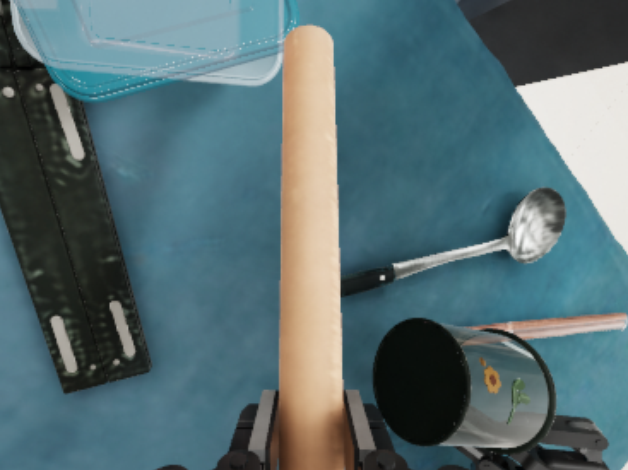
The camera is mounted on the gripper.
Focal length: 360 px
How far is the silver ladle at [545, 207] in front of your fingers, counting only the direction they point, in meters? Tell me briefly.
About 0.236 m along the axis.

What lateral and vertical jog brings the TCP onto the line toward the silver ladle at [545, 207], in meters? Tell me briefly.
Adjust 0.238 m right and 0.076 m up.

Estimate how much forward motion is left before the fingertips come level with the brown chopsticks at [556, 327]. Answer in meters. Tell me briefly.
0.271 m from the fingertips.

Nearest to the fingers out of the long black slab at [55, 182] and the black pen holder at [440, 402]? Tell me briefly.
Go with the black pen holder.

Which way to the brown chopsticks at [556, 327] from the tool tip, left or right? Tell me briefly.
It's right for the brown chopsticks at [556, 327].

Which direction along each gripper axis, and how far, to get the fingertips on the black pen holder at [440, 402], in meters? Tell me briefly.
Move 0.085 m right, 0.045 m down and 0.090 m forward.

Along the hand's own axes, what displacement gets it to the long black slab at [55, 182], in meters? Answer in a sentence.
It's 0.168 m left, 0.096 m up and 0.113 m forward in the gripper's frame.

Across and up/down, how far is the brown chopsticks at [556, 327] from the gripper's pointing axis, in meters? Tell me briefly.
The gripper should go 0.285 m right and 0.061 m down.

